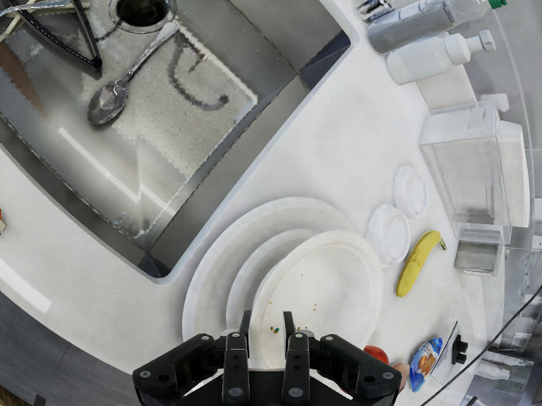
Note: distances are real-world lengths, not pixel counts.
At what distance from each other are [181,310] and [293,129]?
198 millimetres

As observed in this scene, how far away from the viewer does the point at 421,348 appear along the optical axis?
429 millimetres

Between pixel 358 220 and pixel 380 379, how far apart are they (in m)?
0.231

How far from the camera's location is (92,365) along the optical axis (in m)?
0.795

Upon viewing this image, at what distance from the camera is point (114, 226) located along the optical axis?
310mm

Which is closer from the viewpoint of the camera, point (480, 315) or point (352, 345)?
point (352, 345)

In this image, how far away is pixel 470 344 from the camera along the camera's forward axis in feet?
2.712

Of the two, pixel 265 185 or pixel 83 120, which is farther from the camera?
pixel 83 120

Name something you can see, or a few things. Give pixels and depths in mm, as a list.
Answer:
- dish soap bottle (413, 17): 257 mm
- clear rectangular container (468, 139): 322 mm
- metal spoon (109, 106): 299 mm
- white cup lid (388, 232): 321 mm

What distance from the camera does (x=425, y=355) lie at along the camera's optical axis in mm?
439

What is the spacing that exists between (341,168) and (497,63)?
362 millimetres

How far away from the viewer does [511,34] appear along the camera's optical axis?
8.91 inches

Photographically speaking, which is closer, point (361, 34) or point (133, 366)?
point (133, 366)

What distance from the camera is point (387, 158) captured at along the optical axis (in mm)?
347

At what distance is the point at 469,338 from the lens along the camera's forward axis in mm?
792

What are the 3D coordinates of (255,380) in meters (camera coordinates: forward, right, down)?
(0.107, -0.008, 0.086)

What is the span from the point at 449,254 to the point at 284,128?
0.512 meters

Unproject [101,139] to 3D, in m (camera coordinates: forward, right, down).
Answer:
(0.299, -0.229, -0.086)
